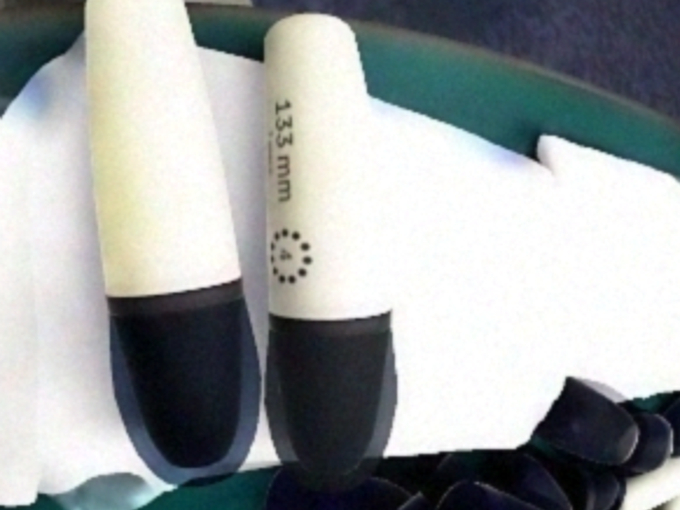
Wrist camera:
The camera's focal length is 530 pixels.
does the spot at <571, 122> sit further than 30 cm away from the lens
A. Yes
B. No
B
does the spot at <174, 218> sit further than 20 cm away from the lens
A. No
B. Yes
A
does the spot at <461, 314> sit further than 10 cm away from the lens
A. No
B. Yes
B
